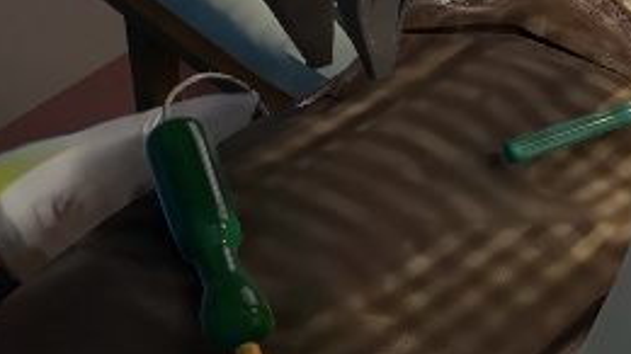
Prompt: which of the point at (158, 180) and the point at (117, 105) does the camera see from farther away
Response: point at (117, 105)

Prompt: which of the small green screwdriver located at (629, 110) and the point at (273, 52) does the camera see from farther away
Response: point at (273, 52)

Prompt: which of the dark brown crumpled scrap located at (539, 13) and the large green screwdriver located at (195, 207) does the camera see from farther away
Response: dark brown crumpled scrap

